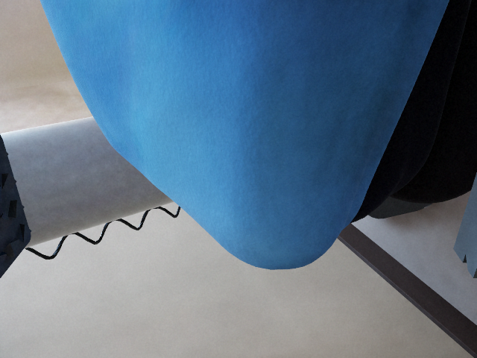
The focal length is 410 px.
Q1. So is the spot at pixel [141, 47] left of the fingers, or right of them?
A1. Left

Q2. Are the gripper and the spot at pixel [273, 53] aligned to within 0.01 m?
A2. Nope

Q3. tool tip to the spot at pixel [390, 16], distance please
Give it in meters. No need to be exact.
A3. Approx. 0.04 m

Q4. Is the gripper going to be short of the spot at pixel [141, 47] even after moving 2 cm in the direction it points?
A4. Yep

